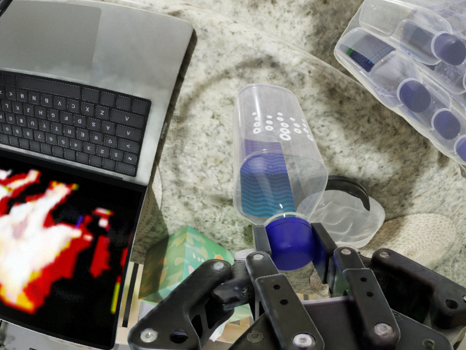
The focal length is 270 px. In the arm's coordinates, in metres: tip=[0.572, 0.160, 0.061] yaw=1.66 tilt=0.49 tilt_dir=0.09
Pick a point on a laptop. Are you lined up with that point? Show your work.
Laptop: at (97, 88)
Going straight down, the gripper lands at: (274, 169)
Gap right in the image ≈ -0.176 m
Gap up in the image ≈ 0.046 m
Image right, in the arm's axes = (cos(yaw), sin(yaw)) = (cos(1.66), sin(1.66)) = (-0.089, 0.996)
Image up, in the arm's axes = (-sin(yaw), cos(yaw)) = (-0.996, -0.089)
Move = gap right × image right + gap up × image up = -0.176 × (-0.089, 0.996) + 0.046 × (-0.996, -0.089) = (-0.030, -0.179) m
Target = tip + move = (0.572, 0.160) + (-0.030, -0.179) = (0.542, -0.019) m
Length of the move = √((-0.030)² + (-0.179)²) = 0.181 m
Lined up (within 0.02 m)? 0.181 ≥ 0.02, so no
